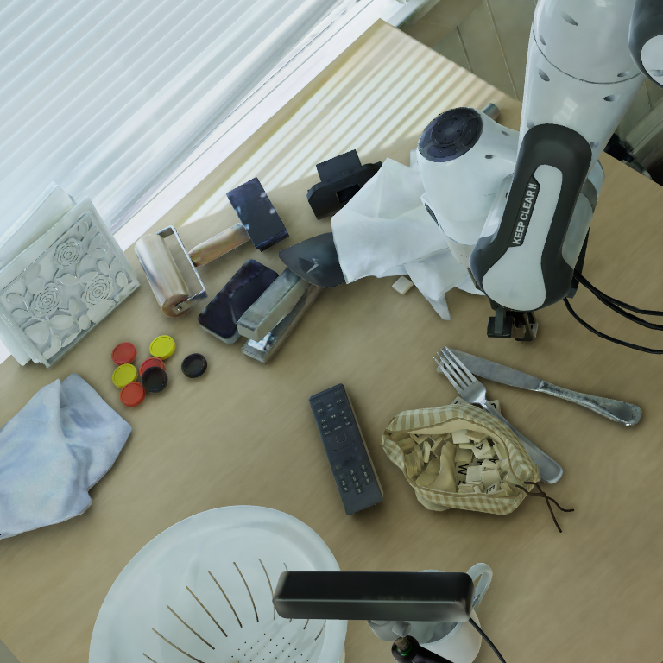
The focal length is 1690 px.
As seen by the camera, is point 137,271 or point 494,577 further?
point 137,271

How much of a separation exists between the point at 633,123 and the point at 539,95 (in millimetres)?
1504

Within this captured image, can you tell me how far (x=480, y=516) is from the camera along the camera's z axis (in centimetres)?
181.0

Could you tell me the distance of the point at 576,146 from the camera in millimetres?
1441

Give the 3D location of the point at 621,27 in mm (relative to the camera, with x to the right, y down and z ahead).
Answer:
(232, -243, 1346)

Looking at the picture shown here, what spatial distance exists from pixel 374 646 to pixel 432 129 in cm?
54.2

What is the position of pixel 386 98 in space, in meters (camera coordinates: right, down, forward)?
(0.071, -0.302, 2.187)

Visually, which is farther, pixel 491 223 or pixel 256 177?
pixel 256 177

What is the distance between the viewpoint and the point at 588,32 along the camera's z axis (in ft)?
4.448

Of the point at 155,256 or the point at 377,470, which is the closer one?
the point at 377,470

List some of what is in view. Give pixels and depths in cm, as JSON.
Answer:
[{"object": "roller", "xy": [174, 302], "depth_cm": 206.7}, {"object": "white carved napkin holder", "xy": [28, 274], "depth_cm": 200.2}, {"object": "pale blue cloth", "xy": [54, 469], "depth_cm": 195.9}, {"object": "checkered bag", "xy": [400, 424], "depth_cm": 185.0}]

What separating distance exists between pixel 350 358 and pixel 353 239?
0.140 m

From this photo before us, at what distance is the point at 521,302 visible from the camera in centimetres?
160.6

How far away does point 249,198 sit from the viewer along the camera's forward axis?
2101 millimetres

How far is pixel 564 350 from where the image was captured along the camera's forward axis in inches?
74.50

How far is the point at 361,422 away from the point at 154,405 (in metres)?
0.268

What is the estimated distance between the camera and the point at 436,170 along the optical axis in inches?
64.37

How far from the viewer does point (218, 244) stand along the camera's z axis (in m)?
2.100
